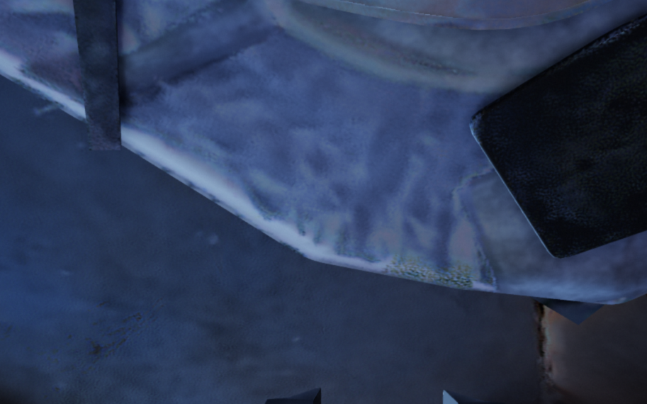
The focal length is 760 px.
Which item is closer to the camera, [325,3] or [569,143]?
[325,3]

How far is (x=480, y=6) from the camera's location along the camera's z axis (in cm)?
32.4

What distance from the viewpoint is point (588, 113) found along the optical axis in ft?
1.21

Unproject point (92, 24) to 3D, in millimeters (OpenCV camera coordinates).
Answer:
(-106, -82, 354)

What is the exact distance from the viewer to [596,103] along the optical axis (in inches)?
14.32

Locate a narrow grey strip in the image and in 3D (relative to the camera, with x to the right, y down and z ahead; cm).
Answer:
(100, 122), at (-11.2, -4.0, 38.6)

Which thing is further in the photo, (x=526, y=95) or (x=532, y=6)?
(x=526, y=95)

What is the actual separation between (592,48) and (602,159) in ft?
0.21

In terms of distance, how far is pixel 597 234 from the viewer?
1.353 ft

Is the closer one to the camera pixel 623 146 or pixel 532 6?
pixel 532 6

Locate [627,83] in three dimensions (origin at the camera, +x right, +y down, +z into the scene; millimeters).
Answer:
(144, -56, 357)

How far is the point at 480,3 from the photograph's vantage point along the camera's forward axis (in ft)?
1.06

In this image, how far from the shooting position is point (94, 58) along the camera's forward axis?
0.36 metres

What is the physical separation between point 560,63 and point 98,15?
0.21 metres

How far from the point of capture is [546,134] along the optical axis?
37.6 cm

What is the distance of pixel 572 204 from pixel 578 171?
0.02 meters

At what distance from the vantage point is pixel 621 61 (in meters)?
0.35

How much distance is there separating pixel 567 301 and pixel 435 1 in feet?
0.74
